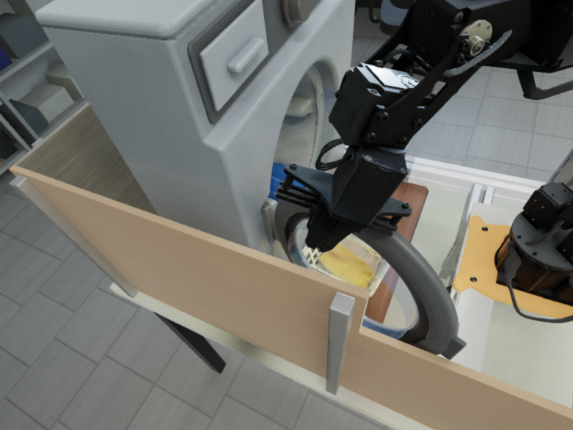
The z-distance from the camera to point (175, 376) is one hundred thirty-five centimetres.
The range offset of the washing machine dial at (298, 10) beyond the washing machine soap drawer at (233, 68) is seven centimetres.
The camera sees point (77, 133) at a depth of fifty-seven centimetres.
From where the picture was taken, point (232, 428) is about one hundred twenty-one centimetres away.
Along the camera's viewing axis, point (203, 383) is one hundred thirty-three centimetres out.
